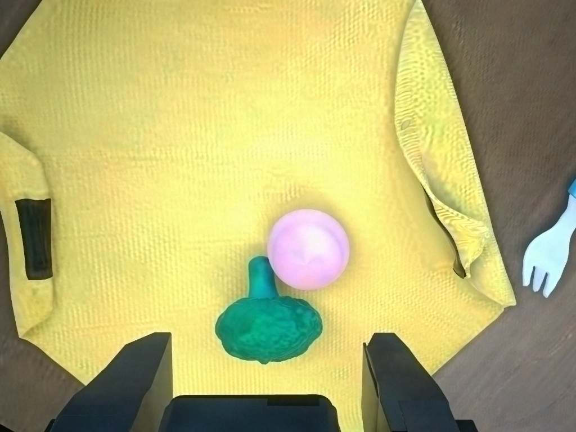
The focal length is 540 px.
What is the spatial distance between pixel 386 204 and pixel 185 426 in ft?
0.719

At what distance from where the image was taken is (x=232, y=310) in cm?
27.5

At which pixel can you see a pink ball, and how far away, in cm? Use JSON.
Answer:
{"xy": [297, 235], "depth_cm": 26.3}

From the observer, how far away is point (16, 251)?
31.1cm

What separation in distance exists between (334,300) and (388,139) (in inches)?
3.73

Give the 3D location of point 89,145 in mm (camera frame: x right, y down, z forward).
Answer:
(-109, -39, 300)

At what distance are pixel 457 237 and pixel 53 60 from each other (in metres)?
0.227

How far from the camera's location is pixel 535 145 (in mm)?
272

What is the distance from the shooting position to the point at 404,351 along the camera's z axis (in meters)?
0.145

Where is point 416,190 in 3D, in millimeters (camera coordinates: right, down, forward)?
(67, -13, 284)

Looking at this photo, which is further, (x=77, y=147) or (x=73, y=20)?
(x=77, y=147)

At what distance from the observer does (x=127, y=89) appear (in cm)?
28.8

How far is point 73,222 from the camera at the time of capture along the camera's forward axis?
1.031 feet

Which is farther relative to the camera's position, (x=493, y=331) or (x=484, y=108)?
(x=493, y=331)

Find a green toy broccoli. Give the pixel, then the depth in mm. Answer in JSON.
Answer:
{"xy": [269, 335], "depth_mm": 266}

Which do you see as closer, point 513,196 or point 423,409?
point 423,409

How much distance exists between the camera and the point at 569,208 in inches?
10.66

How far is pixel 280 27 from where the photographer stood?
0.884 ft

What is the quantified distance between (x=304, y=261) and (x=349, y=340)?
0.250 feet
